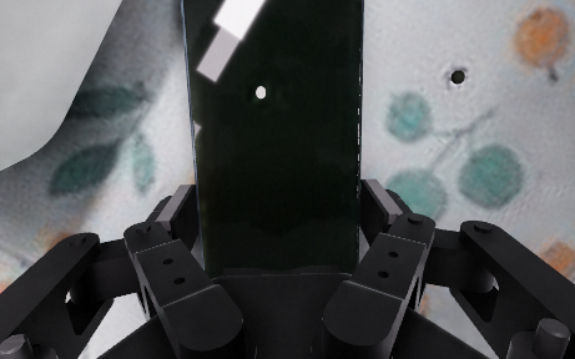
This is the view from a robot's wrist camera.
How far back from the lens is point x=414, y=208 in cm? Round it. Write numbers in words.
sixteen centimetres

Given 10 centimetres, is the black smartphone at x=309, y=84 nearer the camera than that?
no

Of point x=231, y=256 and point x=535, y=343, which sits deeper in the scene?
point x=231, y=256

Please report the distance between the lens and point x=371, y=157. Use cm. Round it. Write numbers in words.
fifteen centimetres

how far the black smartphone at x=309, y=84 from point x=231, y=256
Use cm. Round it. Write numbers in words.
eight centimetres

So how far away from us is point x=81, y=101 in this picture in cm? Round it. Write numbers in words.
fourteen centimetres

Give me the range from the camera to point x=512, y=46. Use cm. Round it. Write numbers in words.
fifteen centimetres

